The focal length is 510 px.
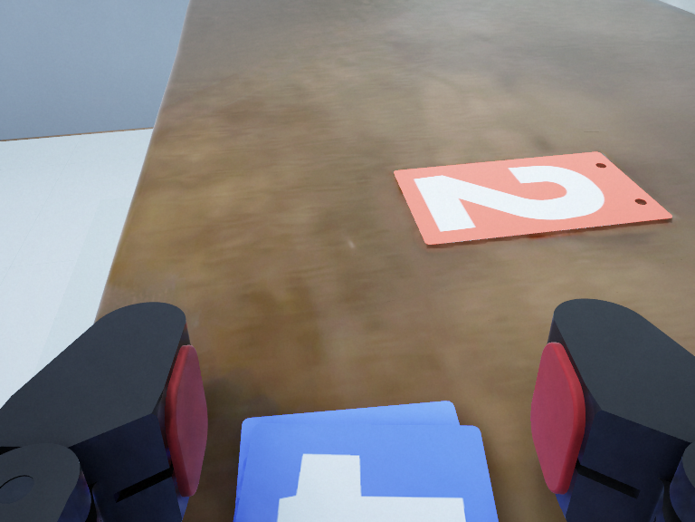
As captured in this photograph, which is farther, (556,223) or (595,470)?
(556,223)

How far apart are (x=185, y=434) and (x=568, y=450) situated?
91 millimetres

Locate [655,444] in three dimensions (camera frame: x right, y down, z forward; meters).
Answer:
(0.064, 0.038, 0.106)

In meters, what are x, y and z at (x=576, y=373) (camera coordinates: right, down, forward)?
(0.055, 0.027, 0.123)

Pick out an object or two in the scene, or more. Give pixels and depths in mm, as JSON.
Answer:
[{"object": "red card", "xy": [547, 183], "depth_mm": 311}]

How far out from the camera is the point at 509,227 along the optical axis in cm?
27.7

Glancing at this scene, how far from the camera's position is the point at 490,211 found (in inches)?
11.38

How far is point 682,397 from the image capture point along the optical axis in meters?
0.113

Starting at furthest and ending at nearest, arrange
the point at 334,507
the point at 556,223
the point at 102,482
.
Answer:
the point at 556,223 → the point at 334,507 → the point at 102,482

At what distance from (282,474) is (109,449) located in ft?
0.232

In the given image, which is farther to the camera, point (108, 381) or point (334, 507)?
point (334, 507)

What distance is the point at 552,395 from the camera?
132mm

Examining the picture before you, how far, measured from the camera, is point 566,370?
12.4cm

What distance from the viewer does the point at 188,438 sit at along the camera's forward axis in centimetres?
12.8

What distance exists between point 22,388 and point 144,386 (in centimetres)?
2.8

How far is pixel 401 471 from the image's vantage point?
165 millimetres

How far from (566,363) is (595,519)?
37 millimetres

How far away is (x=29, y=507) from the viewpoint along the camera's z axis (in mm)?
89
